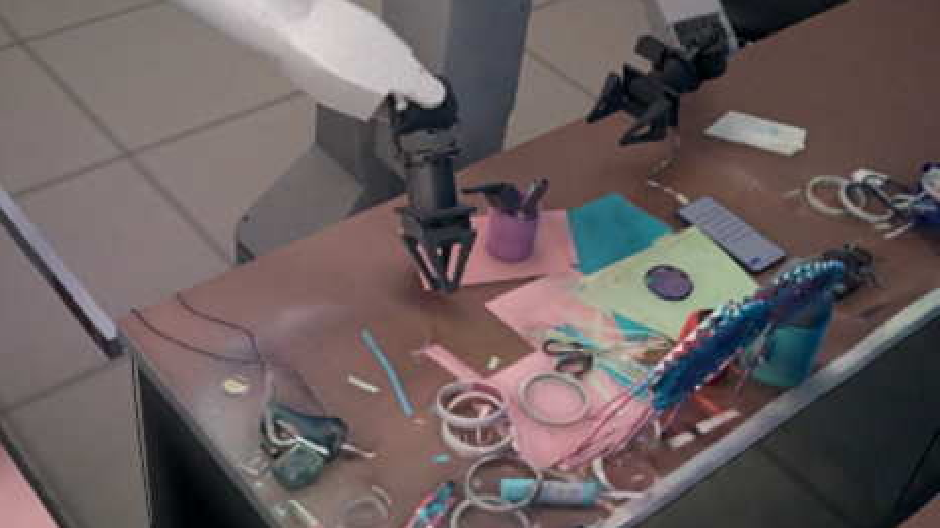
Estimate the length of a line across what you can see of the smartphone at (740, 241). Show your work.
Physical size: about 16.4 cm
Edge pixels: (688, 203), (773, 266)
Size in the image = sqrt((773 - 688)^2 + (266 - 203)^2) = 106 px
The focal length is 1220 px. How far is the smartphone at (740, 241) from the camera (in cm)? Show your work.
Distance = focal length * physical size / size in the image = 1220 * 16.4 / 106 = 188.8 cm
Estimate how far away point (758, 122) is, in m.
2.031
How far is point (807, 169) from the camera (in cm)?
195.3
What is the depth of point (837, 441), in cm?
244.7
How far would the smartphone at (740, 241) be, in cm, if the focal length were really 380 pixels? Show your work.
Distance = focal length * physical size / size in the image = 380 * 16.4 / 106 = 58.8 cm
